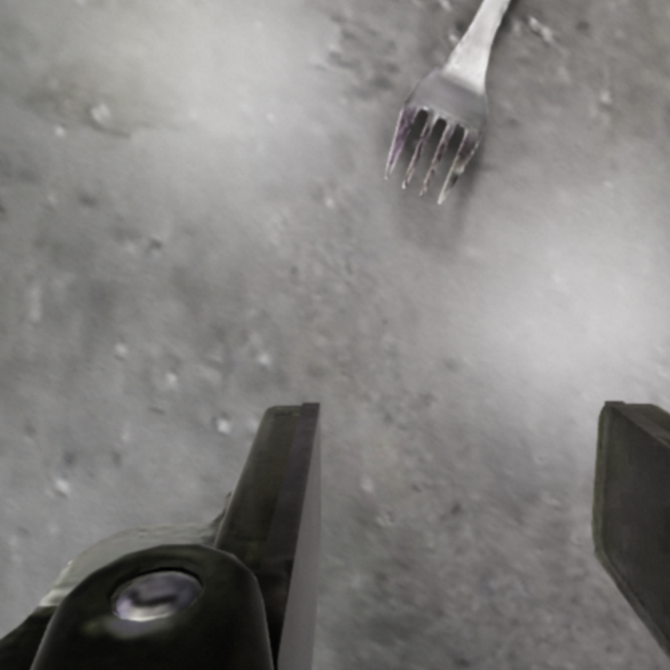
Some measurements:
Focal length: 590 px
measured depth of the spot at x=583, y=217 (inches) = 6.9
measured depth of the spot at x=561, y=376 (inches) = 6.9
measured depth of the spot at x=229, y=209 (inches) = 6.9
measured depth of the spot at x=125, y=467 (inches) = 7.0
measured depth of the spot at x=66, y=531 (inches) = 7.0
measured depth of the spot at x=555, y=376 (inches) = 6.9
